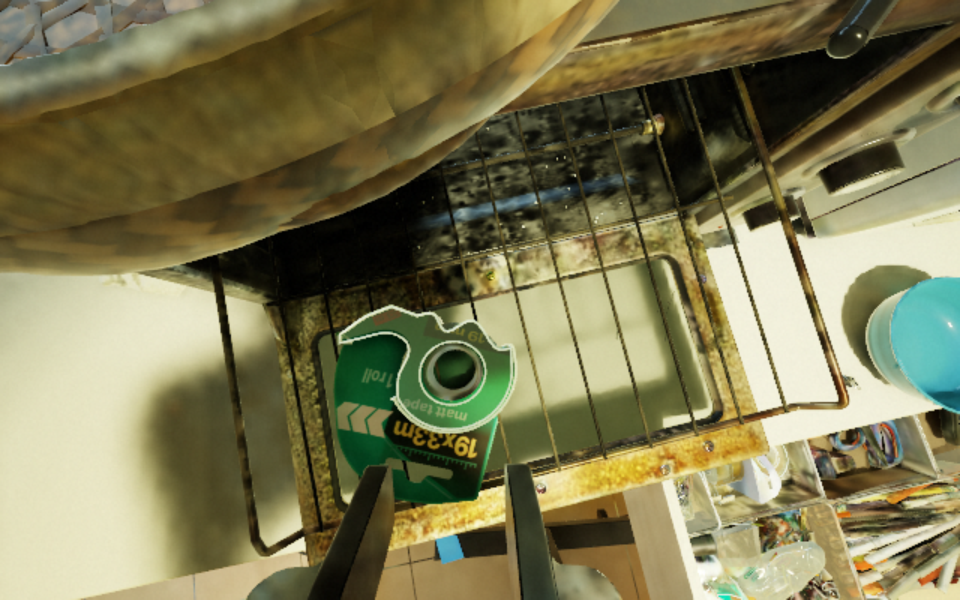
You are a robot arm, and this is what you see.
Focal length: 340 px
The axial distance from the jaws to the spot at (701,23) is 3.0 cm.
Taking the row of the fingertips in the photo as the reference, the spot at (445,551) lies below it.
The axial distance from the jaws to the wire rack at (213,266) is 10.0 cm.
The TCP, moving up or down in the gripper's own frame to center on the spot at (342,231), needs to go 6.1 cm up.
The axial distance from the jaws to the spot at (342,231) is 20.4 cm.
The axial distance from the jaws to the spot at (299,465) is 12.8 cm.
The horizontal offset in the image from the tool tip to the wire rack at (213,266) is 13.5 cm to the left.
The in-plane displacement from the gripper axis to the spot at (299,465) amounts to 12.4 cm to the left and 10.3 cm down.
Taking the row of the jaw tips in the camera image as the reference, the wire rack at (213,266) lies above it.
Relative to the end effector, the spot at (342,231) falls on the left.
